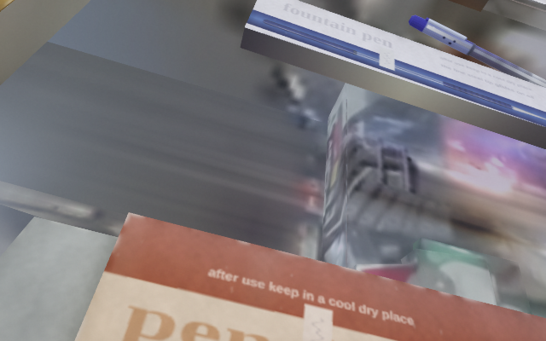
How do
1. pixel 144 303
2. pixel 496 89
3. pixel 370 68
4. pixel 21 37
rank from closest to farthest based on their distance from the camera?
pixel 144 303 < pixel 21 37 < pixel 370 68 < pixel 496 89

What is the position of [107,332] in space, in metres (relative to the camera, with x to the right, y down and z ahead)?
(-0.046, 0.045, 0.114)

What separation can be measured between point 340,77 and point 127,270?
16.6 cm

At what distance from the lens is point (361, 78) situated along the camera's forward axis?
239 millimetres

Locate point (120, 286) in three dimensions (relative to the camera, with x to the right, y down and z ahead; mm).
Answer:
(-46, 35, 123)

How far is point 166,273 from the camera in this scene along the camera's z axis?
5.08 inches

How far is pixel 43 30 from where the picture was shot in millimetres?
195

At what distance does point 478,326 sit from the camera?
0.476 ft

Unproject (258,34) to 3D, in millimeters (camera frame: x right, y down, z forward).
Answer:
(-8, -76, 230)

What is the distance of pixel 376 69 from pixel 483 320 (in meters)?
0.14

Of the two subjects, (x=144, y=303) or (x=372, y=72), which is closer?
(x=144, y=303)

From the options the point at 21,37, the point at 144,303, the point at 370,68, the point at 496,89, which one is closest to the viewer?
the point at 144,303

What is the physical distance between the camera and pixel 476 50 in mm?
297

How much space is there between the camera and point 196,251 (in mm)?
136

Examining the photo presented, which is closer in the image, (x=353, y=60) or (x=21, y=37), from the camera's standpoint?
(x=21, y=37)

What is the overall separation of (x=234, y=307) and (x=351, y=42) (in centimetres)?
17.9

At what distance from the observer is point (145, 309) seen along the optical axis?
12.1 cm

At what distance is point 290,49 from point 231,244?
134 millimetres

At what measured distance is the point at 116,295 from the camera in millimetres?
121

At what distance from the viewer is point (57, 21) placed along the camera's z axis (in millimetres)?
204

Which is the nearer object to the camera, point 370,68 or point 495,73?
point 370,68

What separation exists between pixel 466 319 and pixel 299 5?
201 mm

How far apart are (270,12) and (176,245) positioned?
16.5cm
